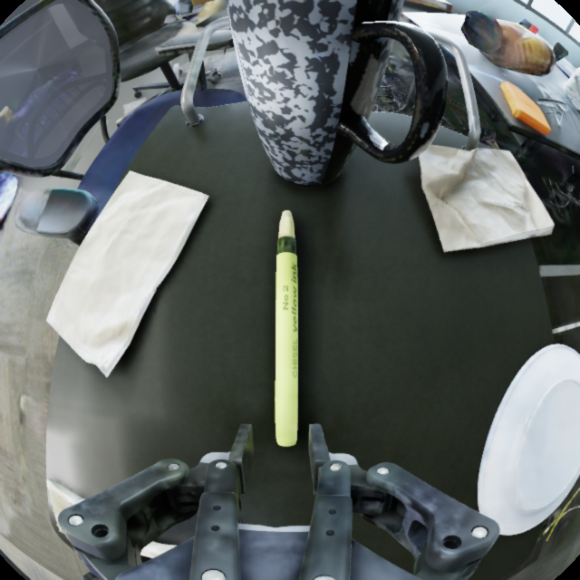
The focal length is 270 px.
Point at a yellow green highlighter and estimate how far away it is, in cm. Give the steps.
Location: (285, 339)
Edge pixels: (275, 349), (298, 349)
Apparent size = 298 - 275 = 23 px
Actual size ~ 1.4 cm
Depth = focal length * actual size / apparent size = 270 * 1.4 / 23 = 16.4 cm
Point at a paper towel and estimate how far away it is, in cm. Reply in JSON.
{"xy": [104, 262], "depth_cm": 18.9}
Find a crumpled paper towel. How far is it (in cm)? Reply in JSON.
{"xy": [492, 206], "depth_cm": 18.7}
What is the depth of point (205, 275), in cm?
18.6
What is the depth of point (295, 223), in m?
0.195
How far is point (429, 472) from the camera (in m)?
0.144
